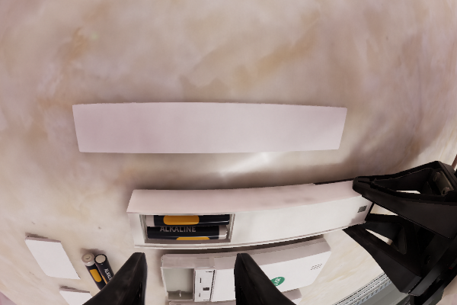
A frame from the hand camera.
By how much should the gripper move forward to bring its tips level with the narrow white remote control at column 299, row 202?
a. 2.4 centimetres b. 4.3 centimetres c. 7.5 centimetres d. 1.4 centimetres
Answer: a.
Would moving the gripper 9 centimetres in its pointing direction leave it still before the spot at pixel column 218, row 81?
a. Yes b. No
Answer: b.
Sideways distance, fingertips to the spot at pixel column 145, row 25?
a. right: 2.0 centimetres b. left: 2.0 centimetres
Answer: b.
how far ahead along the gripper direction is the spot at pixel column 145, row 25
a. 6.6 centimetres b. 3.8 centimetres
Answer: b.
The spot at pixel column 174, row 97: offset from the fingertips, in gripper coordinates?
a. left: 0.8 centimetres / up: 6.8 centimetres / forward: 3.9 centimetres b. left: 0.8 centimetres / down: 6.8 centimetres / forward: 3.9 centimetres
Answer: a.
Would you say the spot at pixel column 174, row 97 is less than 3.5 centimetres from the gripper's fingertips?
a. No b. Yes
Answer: a.
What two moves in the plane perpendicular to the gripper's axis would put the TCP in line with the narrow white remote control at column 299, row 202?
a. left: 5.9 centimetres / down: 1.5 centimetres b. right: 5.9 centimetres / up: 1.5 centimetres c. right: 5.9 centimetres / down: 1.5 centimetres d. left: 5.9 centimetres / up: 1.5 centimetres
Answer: b.
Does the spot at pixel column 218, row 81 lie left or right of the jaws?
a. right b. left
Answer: a.
